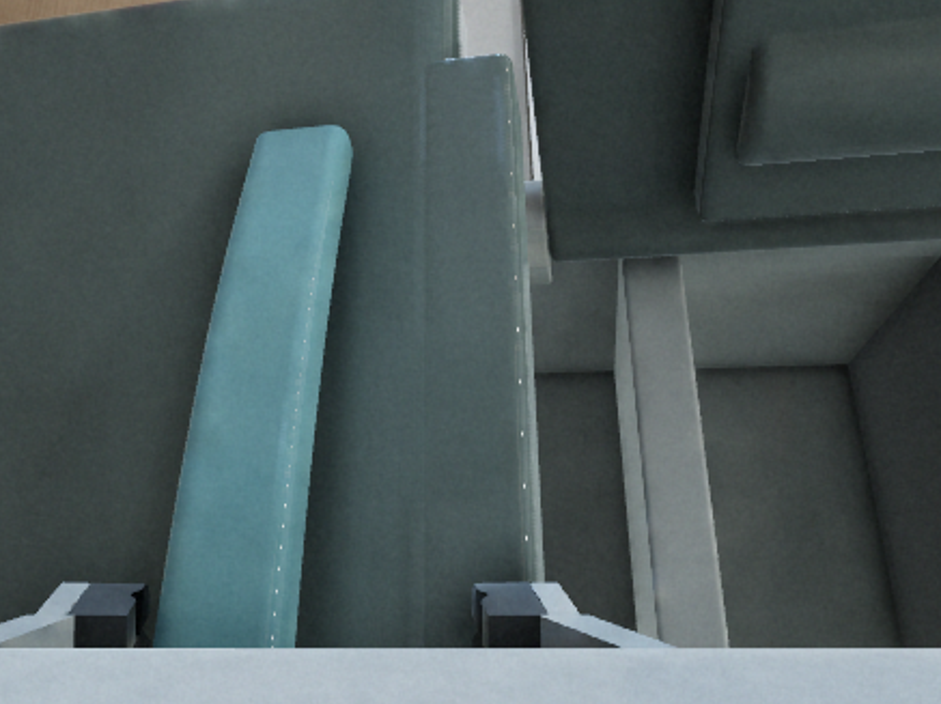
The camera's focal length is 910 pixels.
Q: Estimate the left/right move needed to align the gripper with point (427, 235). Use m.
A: Right 0.024 m
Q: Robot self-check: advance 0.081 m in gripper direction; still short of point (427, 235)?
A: No
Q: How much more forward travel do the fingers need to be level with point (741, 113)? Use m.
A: About 0.094 m
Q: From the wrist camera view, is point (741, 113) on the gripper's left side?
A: No
